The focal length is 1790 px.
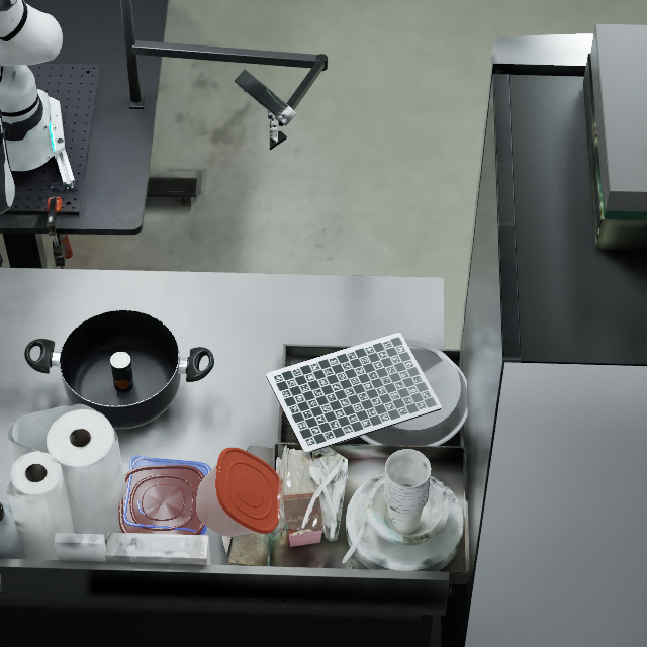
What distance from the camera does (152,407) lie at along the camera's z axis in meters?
3.598

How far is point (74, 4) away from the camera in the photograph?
434.7 cm

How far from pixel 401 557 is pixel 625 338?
2.498 feet

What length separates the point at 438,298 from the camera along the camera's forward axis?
385.8 cm

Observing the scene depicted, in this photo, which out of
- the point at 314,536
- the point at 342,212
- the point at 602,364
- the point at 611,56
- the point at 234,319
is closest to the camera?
the point at 602,364

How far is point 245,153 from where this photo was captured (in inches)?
210.43

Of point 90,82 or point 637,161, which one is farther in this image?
point 90,82

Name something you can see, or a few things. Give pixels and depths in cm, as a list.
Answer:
- black cooking pot (89, 344): 374.4 cm
- small white box (68, 544): 330.8 cm
- checkerboard (339, 381): 359.4 cm

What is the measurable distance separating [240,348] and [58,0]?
1.121 m

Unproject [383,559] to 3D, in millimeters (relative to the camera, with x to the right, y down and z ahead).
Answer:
(113, 445, 3377)

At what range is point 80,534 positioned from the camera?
10.870 ft

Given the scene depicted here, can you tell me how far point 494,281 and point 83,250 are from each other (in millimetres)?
2316

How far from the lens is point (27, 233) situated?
12.897ft

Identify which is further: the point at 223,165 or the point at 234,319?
the point at 223,165

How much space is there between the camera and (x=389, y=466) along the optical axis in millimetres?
3301

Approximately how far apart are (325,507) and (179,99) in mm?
2342

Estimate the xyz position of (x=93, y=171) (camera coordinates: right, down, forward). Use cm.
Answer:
(-51.6, -34.1, 401.8)

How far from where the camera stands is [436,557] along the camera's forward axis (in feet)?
11.078
